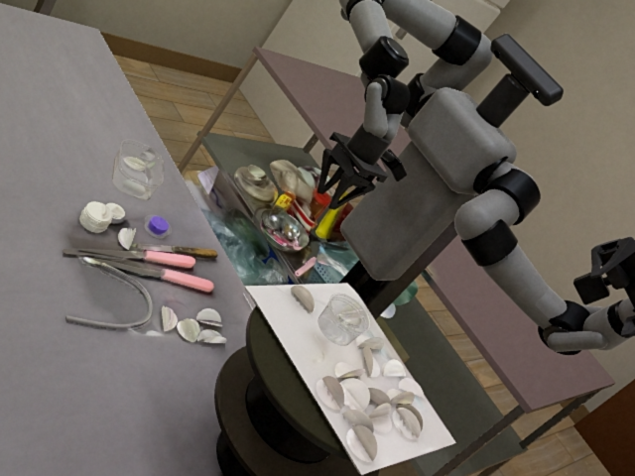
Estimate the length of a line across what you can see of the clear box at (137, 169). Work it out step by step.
Actual size ≈ 11.4 cm
Opposite edges: (114, 160), (163, 180)
Size in the image = sqrt((163 - 114)^2 + (180 - 160)^2) = 53 px
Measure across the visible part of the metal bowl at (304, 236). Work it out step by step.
Actual size ≈ 18.3 cm
Opposite edges: (263, 211), (300, 248)
Size in the image = sqrt((300 - 263)^2 + (248 - 211)^2) = 52 px
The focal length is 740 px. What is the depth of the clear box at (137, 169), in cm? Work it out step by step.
Distance from the camera = focal length * actual size / size in the image = 740 * 11.4 / 53 = 159.2 cm
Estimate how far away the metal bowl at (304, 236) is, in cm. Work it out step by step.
Distance from the camera = focal length * actual size / size in the image = 740 * 18.3 / 52 = 260.4 cm
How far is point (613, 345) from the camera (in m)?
1.315
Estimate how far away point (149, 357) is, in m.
1.249
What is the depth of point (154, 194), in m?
1.584
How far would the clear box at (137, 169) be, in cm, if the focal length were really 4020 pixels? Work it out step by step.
Distance from the camera = focal length * actual size / size in the image = 4020 * 11.4 / 53 = 864.7 cm
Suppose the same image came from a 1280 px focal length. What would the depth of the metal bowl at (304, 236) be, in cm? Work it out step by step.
Distance from the camera = focal length * actual size / size in the image = 1280 * 18.3 / 52 = 450.5 cm
